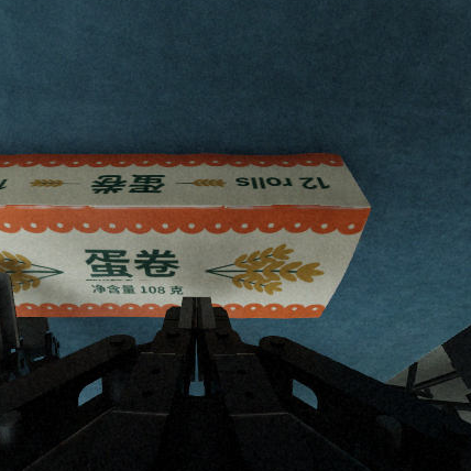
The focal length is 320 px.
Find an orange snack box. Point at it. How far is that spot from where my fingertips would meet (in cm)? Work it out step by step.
Where the fingertips would meet: pixel (196, 321), depth: about 15.2 cm
Orange snack box: pixel (251, 221), depth: about 14.8 cm
Forward = object depth - fingertip depth = 14.8 - 15.2 = -0.4 cm
Right of the fingertips: about 2.5 cm
Down from the fingertips: about -4.7 cm
Straight-line distance = sqrt(forward^2 + right^2 + down^2) = sqrt((-0.4)^2 + 2.5^2 + (-4.7)^2) = 5.3 cm
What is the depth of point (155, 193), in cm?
15.0
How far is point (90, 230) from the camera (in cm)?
15.3
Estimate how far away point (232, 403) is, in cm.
7.1
